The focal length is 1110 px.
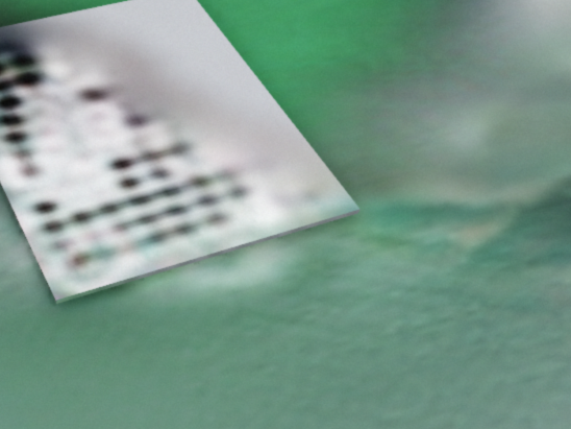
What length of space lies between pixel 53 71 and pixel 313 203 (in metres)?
0.112

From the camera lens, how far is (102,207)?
39.6cm

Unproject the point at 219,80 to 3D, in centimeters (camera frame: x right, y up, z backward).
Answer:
(-2.6, 5.2, -43.0)

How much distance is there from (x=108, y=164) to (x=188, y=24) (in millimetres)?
72

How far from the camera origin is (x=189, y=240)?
0.394m

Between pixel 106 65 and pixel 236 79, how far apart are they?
0.050m

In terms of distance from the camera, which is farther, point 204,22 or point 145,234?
point 204,22

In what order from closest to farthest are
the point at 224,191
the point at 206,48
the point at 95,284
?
the point at 95,284
the point at 224,191
the point at 206,48

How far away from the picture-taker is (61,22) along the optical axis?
1.424 ft

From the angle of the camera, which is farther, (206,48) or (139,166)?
(206,48)

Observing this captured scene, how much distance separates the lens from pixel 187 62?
0.432 m

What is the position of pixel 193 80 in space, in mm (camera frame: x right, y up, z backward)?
(-36, 51, -428)

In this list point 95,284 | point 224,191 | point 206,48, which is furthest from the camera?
point 206,48

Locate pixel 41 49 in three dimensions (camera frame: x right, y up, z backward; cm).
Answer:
(-9.4, 6.4, -42.6)

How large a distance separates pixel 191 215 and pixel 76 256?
4.4 centimetres

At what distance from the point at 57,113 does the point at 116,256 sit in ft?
0.209

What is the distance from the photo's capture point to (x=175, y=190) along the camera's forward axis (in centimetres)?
40.3

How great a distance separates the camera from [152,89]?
0.424 m

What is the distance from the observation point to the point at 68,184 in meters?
0.399

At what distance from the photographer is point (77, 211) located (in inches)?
15.52

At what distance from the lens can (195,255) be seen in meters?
0.392

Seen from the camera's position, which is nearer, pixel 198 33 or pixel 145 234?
pixel 145 234
